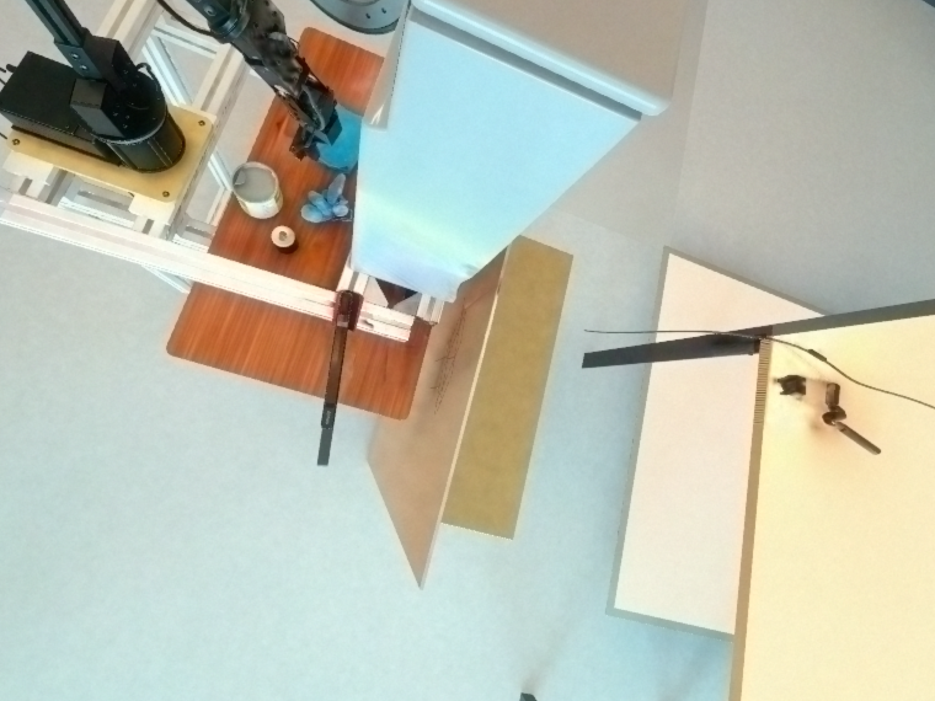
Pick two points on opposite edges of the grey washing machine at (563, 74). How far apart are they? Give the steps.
Physical size ≈ 13.9 cm
Edge pixels: (400, 18), (665, 109)
Apparent size = √((665 − 400)² + (109 − 18)²) = 280 px
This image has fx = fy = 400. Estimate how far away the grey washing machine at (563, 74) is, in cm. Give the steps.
Distance = focal length × physical size ÷ apparent size = 400 × 13.9 ÷ 280 = 19.9 cm
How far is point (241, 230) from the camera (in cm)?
61.7
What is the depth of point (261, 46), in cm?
38.2
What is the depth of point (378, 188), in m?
0.34
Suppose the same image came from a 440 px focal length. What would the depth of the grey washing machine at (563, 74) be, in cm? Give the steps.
Distance = focal length × physical size ÷ apparent size = 440 × 13.9 ÷ 280 = 21.8 cm
